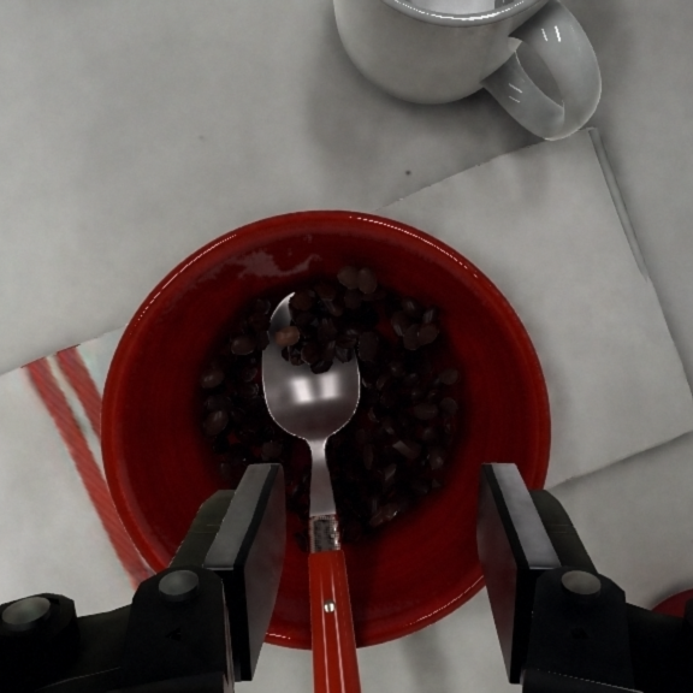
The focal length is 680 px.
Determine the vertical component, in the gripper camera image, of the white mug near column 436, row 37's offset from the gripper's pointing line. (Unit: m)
0.104 m up
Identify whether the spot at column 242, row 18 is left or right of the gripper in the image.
Left
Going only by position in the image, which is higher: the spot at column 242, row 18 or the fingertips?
The spot at column 242, row 18
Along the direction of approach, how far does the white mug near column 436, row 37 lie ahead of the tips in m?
Around 0.101 m
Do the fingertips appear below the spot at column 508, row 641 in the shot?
No
